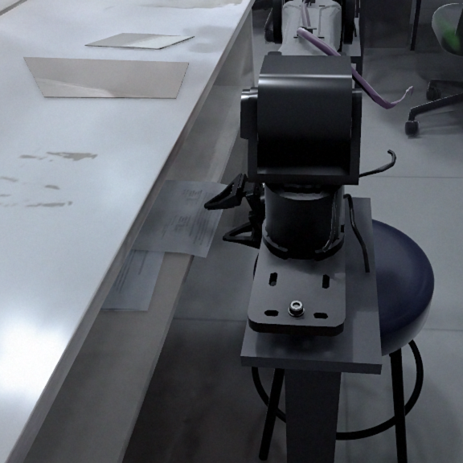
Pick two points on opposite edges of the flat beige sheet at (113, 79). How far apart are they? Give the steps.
True span ≈ 23.7 cm
Opposite edges: (33, 77), (182, 82)
Span in pixels = √((182 − 33)² + (82 − 77)²) = 149 px
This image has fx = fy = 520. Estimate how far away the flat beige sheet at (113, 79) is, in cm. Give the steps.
Distance from the camera = focal length × true span ÷ span in pixels = 520 × 23.7 ÷ 149 = 82.7 cm
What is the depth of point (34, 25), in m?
1.03
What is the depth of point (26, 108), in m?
0.73
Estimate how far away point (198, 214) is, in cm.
91.9
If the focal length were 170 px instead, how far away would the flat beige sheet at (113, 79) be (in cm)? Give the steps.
Distance from the camera = focal length × true span ÷ span in pixels = 170 × 23.7 ÷ 149 = 27.0 cm
